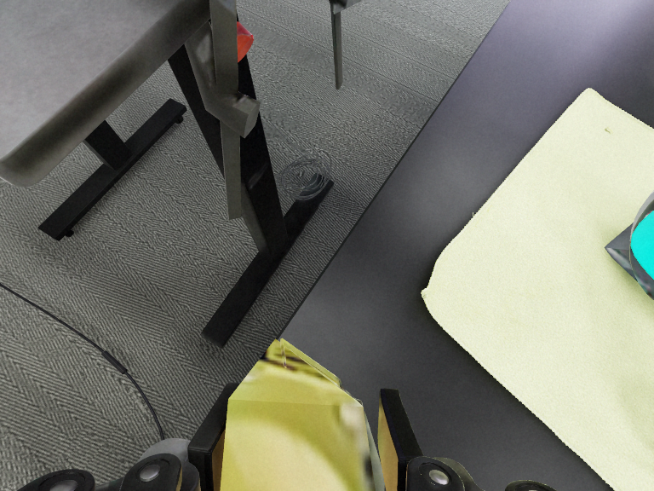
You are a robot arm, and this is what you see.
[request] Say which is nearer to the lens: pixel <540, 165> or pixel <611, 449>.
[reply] Pixel <611, 449>.
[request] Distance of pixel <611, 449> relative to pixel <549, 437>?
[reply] 42 mm.
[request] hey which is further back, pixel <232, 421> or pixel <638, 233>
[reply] Pixel <638, 233>.
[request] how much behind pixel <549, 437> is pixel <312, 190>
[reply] 835 mm.
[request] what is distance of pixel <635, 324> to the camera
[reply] 270 mm.
